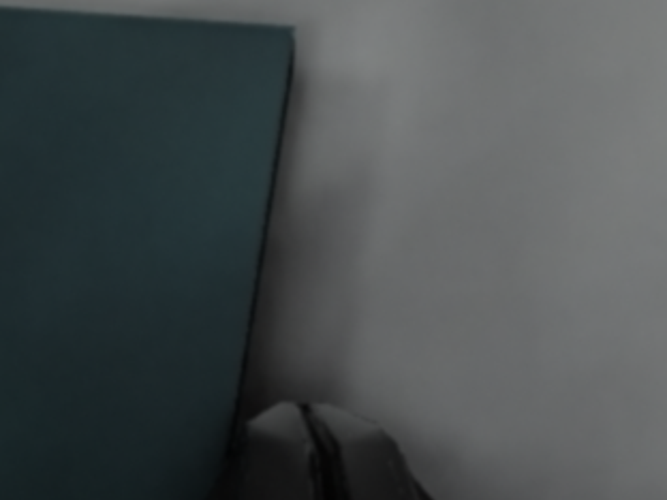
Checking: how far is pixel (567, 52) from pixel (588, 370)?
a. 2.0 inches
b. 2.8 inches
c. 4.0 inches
b.
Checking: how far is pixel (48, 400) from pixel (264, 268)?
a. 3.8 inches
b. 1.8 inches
b.
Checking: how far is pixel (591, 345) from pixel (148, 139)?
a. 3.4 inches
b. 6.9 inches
a.
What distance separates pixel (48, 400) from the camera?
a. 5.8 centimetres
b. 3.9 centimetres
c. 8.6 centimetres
c.
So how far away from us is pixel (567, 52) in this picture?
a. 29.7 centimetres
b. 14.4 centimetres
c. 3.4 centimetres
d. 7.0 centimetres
b.
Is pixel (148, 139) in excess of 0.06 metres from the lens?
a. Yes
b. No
a.
